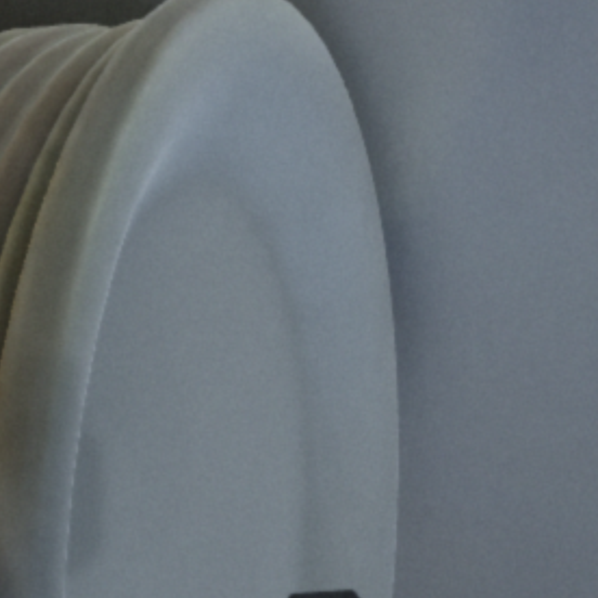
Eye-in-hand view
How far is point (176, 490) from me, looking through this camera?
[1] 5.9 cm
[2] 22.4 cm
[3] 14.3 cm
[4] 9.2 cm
2
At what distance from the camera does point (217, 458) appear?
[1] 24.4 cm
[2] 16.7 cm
1
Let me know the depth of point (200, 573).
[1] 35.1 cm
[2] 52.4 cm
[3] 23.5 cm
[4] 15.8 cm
3
